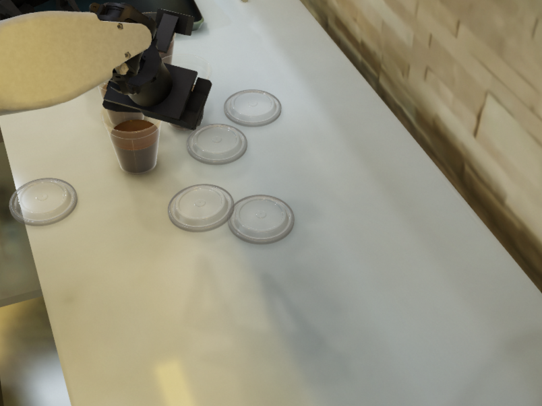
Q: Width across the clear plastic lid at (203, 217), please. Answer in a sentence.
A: The true width of the clear plastic lid at (203, 217) is 9.4 cm.
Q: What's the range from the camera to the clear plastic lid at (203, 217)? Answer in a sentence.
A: The clear plastic lid at (203, 217) sits 111.5 cm from the camera.
